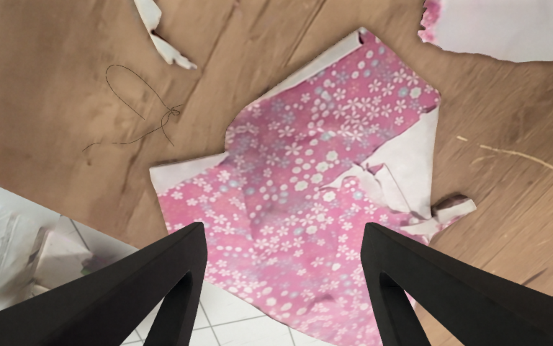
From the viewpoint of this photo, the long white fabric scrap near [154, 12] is 178 mm away.
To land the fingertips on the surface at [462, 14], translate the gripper 129 mm to the right, 81 mm up and 143 mm forward.
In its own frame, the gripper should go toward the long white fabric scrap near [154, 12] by 89 mm to the left and 82 mm up.
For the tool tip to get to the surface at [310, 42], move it 23 mm to the right, 64 mm up and 145 mm forward.
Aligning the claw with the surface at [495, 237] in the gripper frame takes 207 mm to the right and 103 mm down.
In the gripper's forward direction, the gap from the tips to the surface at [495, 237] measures 129 mm.
